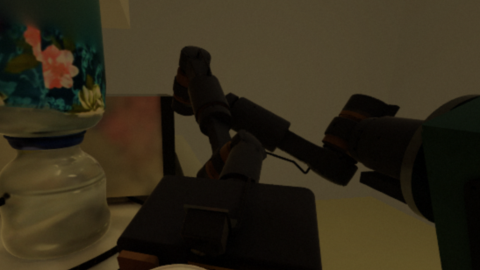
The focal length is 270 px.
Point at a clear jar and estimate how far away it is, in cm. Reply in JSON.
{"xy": [42, 212], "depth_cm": 57.1}
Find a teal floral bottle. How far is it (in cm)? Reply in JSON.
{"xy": [24, 77], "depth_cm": 49.3}
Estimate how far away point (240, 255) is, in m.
0.172
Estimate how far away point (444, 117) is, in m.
0.272
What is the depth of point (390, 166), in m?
0.404
